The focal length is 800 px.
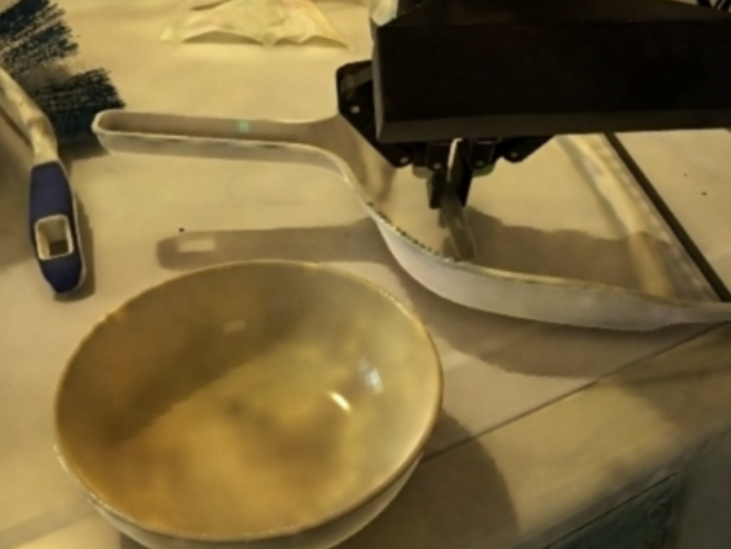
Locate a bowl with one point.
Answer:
[181, 449]

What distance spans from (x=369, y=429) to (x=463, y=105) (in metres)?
0.14

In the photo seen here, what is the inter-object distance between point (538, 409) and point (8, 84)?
399mm

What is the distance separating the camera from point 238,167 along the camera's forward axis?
0.52 meters

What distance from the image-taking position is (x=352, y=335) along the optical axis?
1.153 ft

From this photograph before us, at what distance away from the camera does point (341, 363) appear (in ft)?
1.16

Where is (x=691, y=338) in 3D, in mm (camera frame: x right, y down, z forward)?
(161, 32, 393)

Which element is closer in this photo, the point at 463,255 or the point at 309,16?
the point at 463,255

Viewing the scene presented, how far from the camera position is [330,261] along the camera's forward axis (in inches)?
17.36

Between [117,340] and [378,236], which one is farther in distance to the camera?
[378,236]

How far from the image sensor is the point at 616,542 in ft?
1.12

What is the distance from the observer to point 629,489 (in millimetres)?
332

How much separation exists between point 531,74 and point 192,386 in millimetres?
193

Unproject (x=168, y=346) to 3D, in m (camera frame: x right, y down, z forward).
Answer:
(-0.085, 0.031, 0.347)

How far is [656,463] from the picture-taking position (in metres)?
0.34

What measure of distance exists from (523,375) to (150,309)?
0.560ft

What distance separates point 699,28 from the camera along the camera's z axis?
0.28 meters

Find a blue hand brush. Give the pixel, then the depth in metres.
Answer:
(56,224), 0.432 metres
